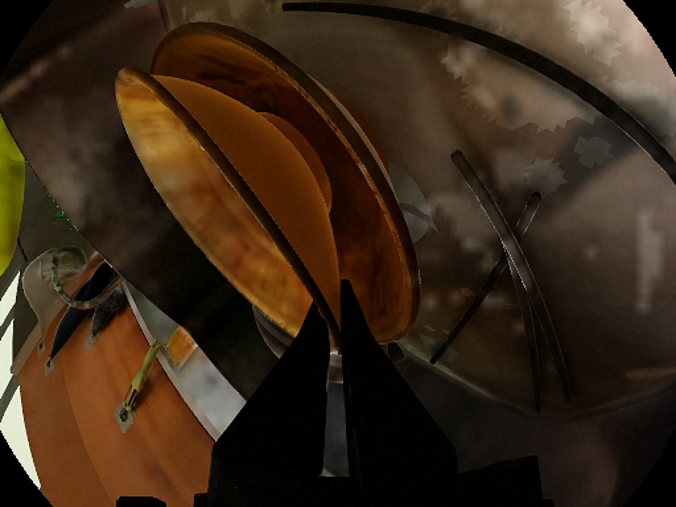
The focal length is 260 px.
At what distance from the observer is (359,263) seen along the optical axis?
0.167 meters

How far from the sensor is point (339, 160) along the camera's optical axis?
126 mm

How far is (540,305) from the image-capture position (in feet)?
0.356

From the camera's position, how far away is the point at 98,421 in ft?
1.105

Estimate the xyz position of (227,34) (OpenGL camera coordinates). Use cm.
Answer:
(-2.9, 5.7, -4.8)

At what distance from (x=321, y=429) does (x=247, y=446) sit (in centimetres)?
5.2

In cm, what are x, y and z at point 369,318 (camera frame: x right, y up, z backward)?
(1.8, -3.8, -15.0)

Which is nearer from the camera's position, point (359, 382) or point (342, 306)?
point (359, 382)

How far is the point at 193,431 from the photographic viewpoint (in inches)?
13.80

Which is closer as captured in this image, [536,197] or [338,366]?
[536,197]

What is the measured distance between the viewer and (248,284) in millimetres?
191

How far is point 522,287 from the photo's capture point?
0.379 ft

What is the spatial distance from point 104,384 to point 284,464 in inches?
28.23

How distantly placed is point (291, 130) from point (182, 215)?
0.405 ft

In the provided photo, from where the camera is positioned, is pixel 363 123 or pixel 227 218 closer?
pixel 363 123

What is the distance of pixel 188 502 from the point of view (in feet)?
0.845

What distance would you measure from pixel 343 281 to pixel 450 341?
0.532 feet
